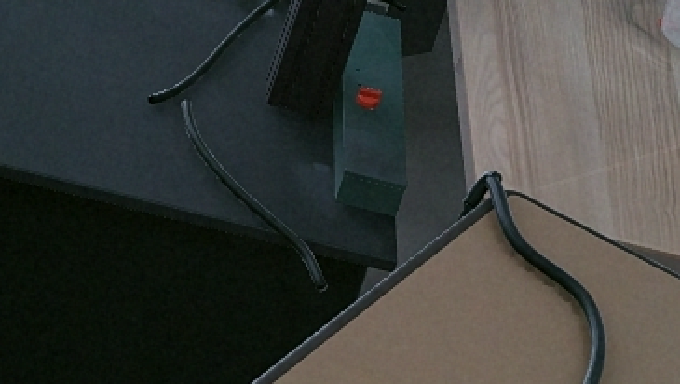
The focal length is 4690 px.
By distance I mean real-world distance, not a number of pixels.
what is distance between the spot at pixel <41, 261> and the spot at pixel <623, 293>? about 69 centimetres
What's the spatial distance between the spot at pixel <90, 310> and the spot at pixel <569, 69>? about 50 centimetres
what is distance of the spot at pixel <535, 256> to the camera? about 377 centimetres
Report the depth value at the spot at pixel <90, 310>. about 430 centimetres
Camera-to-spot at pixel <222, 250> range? about 426 centimetres
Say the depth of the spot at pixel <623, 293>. about 379 centimetres
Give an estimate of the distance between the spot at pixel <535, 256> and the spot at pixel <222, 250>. about 56 centimetres
